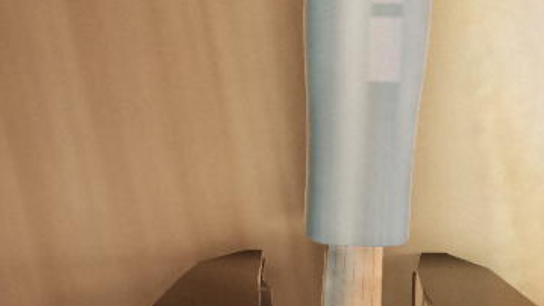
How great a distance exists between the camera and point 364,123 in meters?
0.112

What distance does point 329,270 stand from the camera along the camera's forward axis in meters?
0.124

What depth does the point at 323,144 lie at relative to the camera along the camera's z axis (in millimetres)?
114

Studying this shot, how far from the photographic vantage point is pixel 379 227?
11.5cm

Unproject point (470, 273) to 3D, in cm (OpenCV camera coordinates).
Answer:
(2.8, 1.7, 12.5)

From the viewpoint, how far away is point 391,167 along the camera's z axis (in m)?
0.114

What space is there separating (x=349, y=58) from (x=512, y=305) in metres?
0.038

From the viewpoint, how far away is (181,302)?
0.366ft

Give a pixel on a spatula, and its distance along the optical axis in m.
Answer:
(375,156), 0.113 m

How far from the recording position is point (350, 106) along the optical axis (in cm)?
11.2

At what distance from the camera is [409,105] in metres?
0.112

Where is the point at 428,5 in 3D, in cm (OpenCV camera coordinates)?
(2.0, -1.9, 11.0)
